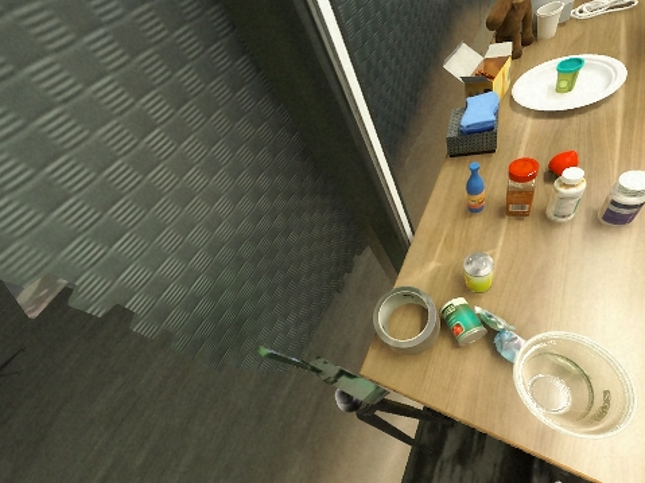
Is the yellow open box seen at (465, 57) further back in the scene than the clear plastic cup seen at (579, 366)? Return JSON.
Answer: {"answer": true}
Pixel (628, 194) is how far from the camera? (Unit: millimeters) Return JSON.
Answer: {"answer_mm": 312}
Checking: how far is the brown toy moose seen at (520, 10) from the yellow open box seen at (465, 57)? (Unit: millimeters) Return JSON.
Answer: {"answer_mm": 210}
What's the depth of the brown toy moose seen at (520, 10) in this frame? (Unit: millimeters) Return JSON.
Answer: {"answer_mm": 659}
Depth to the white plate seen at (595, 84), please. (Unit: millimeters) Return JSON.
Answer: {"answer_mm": 530}
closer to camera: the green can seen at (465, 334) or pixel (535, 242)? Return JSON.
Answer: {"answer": "green can seen at (465, 334)"}
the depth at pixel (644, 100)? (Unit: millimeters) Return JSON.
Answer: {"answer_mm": 451}
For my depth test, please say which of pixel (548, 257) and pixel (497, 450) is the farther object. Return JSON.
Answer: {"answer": "pixel (497, 450)"}
